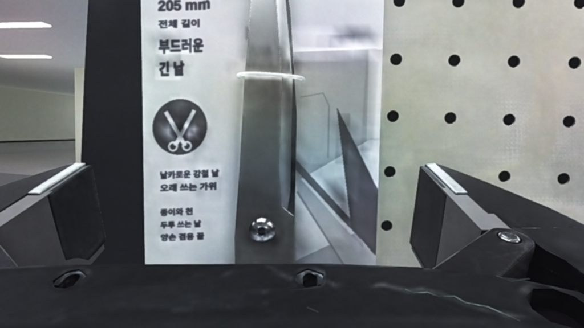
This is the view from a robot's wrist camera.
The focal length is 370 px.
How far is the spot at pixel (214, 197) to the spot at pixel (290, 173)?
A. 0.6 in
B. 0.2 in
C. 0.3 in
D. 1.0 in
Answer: D.
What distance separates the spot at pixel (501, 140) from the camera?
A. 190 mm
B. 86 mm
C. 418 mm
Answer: A.
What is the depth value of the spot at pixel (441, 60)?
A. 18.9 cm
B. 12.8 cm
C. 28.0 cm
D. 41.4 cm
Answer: A.
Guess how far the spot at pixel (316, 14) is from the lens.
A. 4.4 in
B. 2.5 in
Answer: A.
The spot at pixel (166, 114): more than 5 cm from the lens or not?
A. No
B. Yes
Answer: B.
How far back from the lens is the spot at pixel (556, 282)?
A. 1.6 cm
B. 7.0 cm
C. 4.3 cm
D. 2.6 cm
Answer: B.
